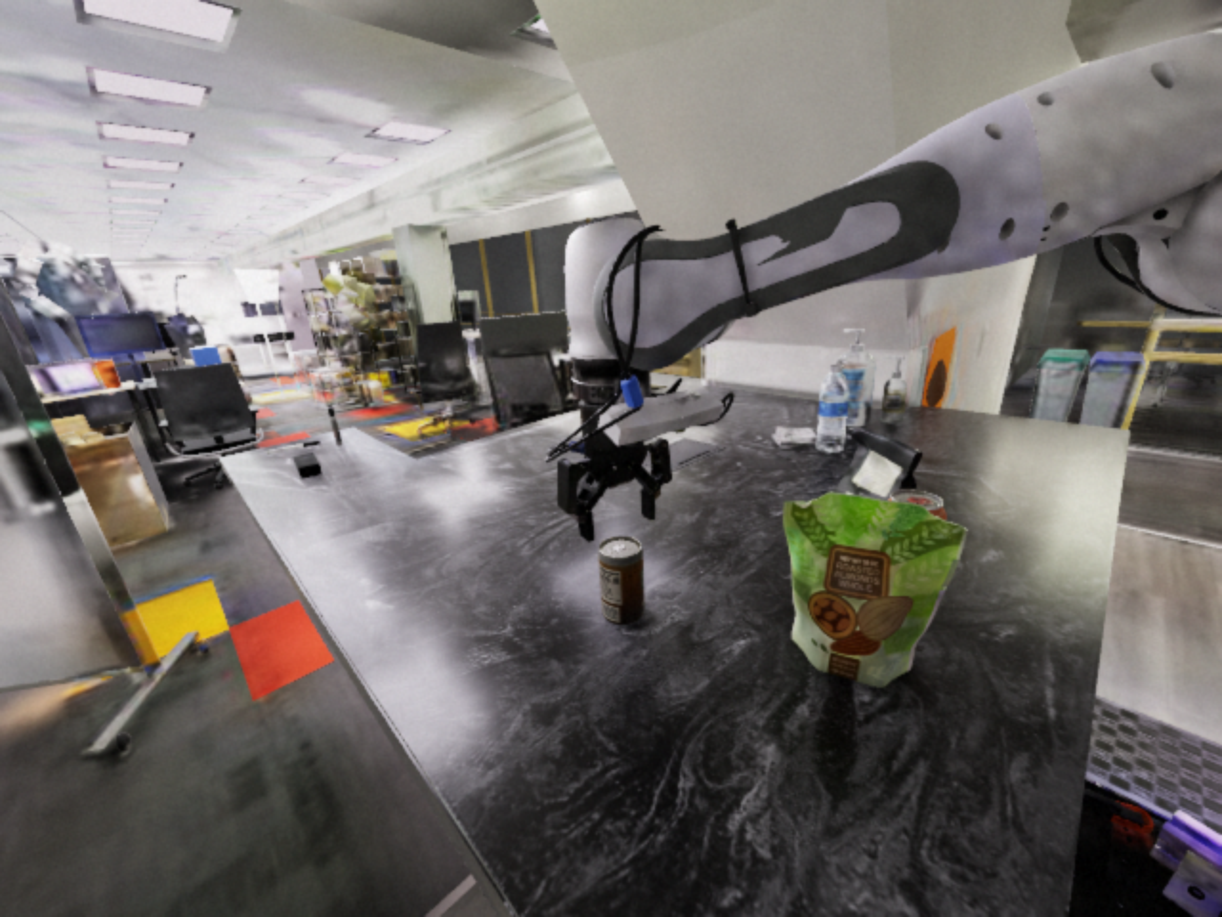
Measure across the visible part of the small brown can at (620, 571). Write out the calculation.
True size ≈ 11.1 cm
Opposite edges: (619, 536), (623, 624)
Apparent size = √((623 − 619)² + (624 − 536)²) = 88 px
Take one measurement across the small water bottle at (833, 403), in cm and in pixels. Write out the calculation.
True size ≈ 19.1 cm
Opposite edges: (829, 452), (836, 372)
Apparent size = √((836 − 829)² + (452 − 372)²) = 80 px
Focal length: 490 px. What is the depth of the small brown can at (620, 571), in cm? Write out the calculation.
Depth = focal length × true size / apparent size = 490 × 11.1 / 88 = 61.8 cm
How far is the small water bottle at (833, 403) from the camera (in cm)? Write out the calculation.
Depth = focal length × true size / apparent size = 490 × 19.1 / 80 = 117.0 cm
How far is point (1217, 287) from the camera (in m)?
0.302
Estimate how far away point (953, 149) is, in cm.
31.9
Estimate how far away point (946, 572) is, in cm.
48.4
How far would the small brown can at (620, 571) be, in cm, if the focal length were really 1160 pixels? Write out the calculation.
Depth = focal length × true size / apparent size = 1160 × 11.1 / 88 = 146.3 cm
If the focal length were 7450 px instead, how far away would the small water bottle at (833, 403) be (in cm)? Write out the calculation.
Depth = focal length × true size / apparent size = 7450 × 19.1 / 80 = 1778.7 cm
